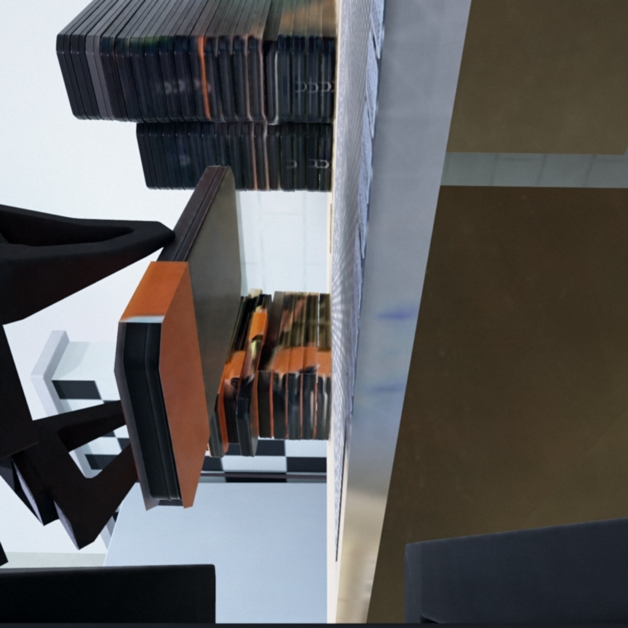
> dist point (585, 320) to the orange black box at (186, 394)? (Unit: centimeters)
67.2 centimetres.
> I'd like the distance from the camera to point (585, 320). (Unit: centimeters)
76.8 centimetres.
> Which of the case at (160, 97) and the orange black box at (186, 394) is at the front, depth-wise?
The orange black box.
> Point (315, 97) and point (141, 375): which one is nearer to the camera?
Point (141, 375).
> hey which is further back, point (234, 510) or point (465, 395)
Point (234, 510).
